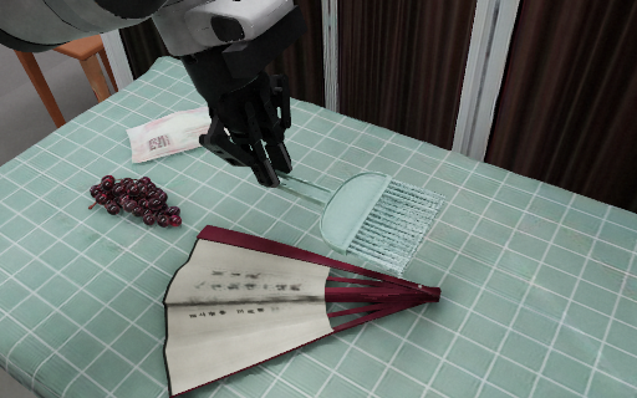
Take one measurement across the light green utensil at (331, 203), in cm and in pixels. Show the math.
Physical span ≈ 16.9 cm
Opposite edges: (278, 184), (424, 236)
Span in pixels = √((424 - 278)² + (236 - 184)²) = 155 px
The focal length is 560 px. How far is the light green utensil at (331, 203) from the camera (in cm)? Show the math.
Distance = focal length · physical span / span in pixels = 560 · 16.9 / 155 = 61.1 cm
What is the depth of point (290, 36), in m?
0.515
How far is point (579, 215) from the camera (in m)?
0.773
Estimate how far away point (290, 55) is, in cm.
133.4
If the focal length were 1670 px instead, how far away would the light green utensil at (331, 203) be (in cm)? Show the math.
Distance = focal length · physical span / span in pixels = 1670 · 16.9 / 155 = 182.1 cm
